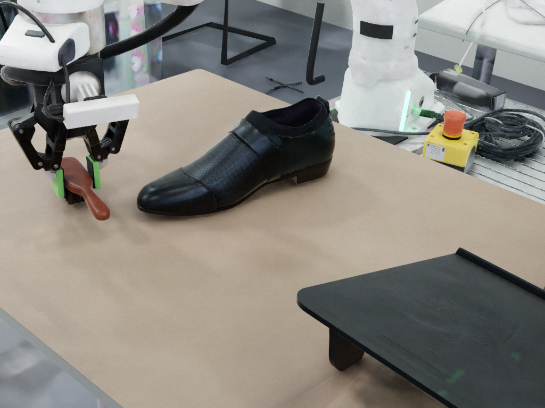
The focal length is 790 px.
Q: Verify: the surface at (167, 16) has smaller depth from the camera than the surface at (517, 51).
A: yes
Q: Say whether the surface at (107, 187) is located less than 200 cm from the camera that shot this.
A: yes
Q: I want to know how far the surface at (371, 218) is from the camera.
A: approx. 95.8 cm
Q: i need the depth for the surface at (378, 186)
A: approx. 102.8 cm
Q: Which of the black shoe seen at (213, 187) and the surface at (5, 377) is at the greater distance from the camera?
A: the surface at (5, 377)
